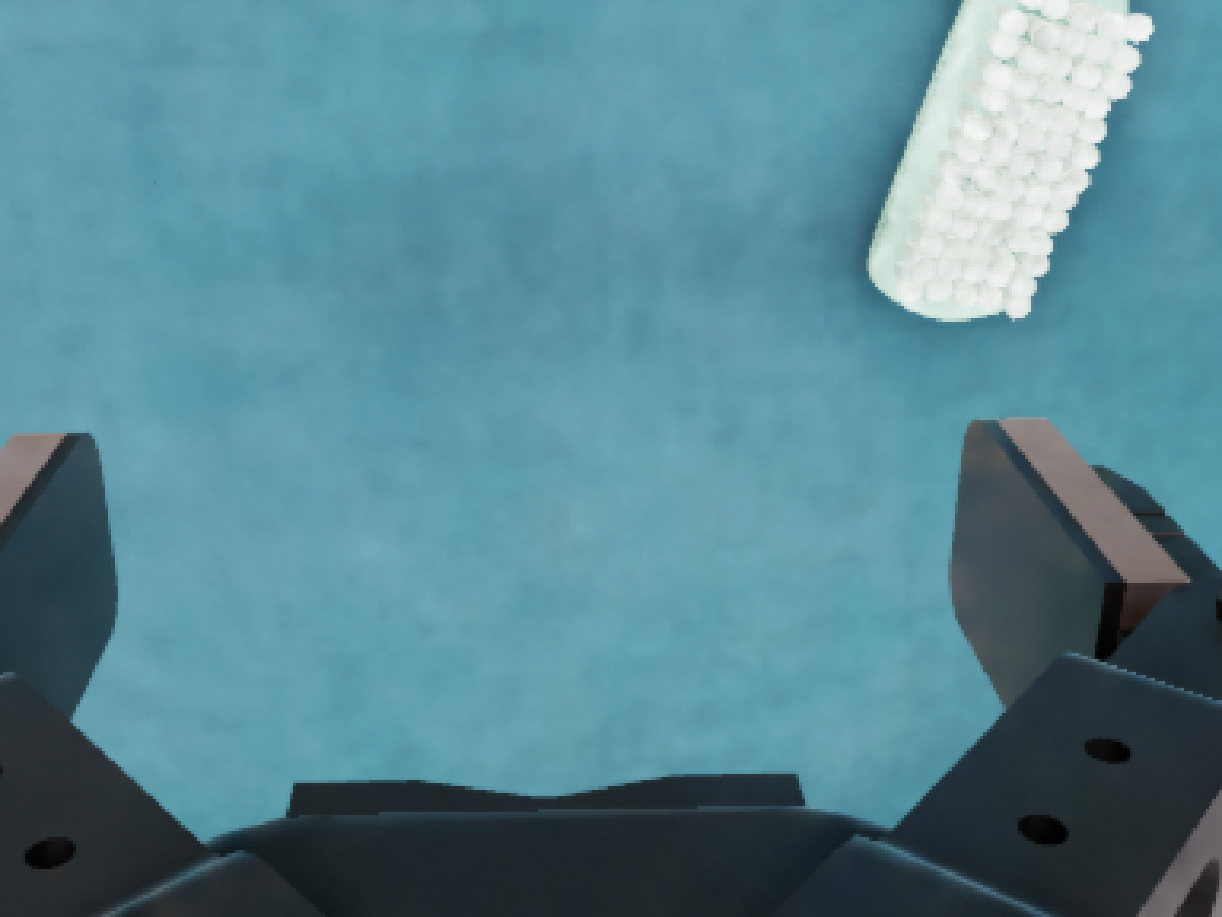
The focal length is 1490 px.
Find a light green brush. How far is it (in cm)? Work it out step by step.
Position in the image: (962, 227)
Endpoints: (917, 115), (1087, 183)
Span in pixels = √((1087 - 917)² + (183 - 115)²) = 183 px
Physical span ≈ 3.7 cm
Distance from the camera = focal length · physical span / span in pixels = 1490 · 3.7 / 183 = 30.1 cm
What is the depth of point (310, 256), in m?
0.326
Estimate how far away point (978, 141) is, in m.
0.294
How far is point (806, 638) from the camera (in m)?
0.371
